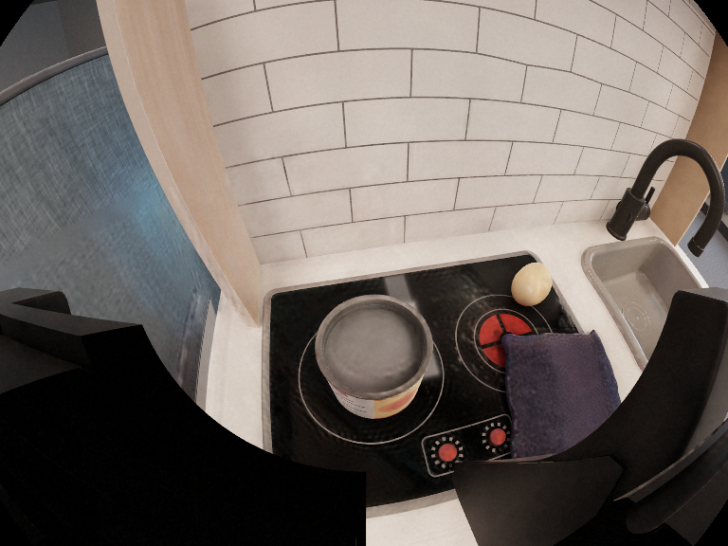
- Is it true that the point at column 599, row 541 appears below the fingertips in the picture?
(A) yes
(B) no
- (A) yes
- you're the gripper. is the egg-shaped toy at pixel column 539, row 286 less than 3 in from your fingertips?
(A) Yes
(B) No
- (B) No
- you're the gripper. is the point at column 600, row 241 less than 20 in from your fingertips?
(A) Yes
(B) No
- (A) Yes
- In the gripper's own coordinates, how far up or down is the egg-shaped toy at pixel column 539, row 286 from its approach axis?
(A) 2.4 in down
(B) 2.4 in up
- (B) 2.4 in up
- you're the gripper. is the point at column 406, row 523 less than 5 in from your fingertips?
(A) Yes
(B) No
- (A) Yes
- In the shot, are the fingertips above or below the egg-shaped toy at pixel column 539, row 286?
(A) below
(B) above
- (A) below
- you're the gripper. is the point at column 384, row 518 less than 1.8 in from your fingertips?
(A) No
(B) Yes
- (A) No
